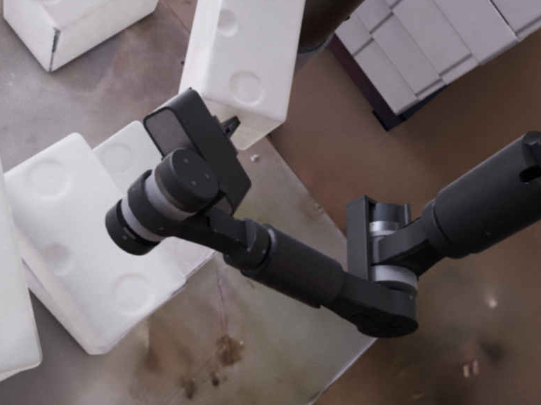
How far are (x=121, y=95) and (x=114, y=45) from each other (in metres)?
0.09

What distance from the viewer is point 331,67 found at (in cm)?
224.7

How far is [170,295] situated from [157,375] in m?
0.33

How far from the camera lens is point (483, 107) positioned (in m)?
2.44

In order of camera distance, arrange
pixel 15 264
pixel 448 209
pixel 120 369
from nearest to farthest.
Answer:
pixel 15 264
pixel 448 209
pixel 120 369

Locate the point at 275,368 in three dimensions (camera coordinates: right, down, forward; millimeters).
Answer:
(8, 275, 1145)

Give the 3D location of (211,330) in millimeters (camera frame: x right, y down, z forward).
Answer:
(-95, 207, 1121)

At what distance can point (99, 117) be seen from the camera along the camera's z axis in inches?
44.46

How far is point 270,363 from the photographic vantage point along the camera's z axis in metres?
1.14

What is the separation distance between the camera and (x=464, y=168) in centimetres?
235.1

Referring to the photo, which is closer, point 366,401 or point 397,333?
point 397,333

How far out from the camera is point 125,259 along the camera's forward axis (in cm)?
78.9

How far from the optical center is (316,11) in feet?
3.61

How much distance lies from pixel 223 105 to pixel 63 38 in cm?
30.2

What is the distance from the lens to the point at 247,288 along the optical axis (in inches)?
45.57

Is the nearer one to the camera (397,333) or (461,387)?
(397,333)

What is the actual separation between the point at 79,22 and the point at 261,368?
2.003 ft
